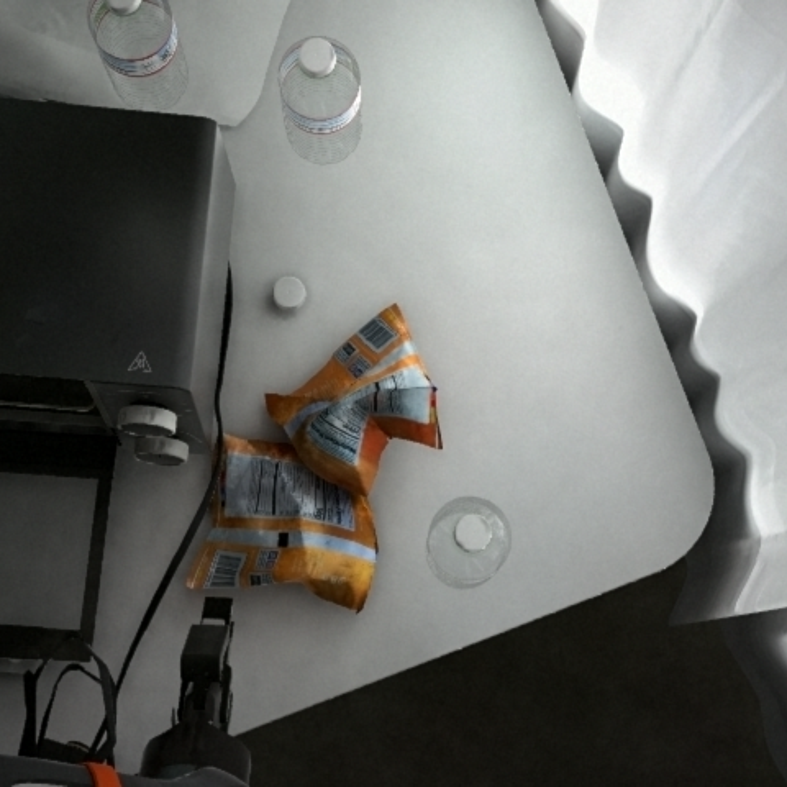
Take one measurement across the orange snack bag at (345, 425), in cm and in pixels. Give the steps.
Real size ~ 12.3 cm
Edges: (300, 458), (426, 369)
Size in the image = sqrt((426 - 300)**2 + (458 - 369)**2) = 154 px
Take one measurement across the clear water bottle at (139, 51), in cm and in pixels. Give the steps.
Real size ~ 6.1 cm
Edges: (103, 62), (180, 39)
Size in the image = sqrt((180 - 103)**2 + (62 - 39)**2) = 80 px
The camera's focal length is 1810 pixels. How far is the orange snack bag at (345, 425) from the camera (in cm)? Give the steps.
Distance from the camera = focal length * real size / size in the image = 1810 * 12.3 / 154 = 144.6 cm
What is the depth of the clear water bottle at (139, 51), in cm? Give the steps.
Distance from the camera = focal length * real size / size in the image = 1810 * 6.1 / 80 = 138.0 cm
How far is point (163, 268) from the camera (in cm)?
129.1
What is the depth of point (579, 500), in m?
1.51
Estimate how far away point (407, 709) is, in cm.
219.6
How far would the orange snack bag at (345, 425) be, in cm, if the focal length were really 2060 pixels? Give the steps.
Distance from the camera = focal length * real size / size in the image = 2060 * 12.3 / 154 = 164.5 cm
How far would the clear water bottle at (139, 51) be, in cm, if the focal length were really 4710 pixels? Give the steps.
Distance from the camera = focal length * real size / size in the image = 4710 * 6.1 / 80 = 359.1 cm
